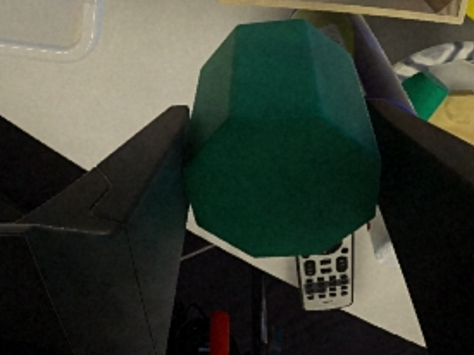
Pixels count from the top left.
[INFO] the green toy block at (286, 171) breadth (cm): 3.6
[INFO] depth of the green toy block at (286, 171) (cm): 8.9
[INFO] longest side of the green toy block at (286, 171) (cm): 5.3
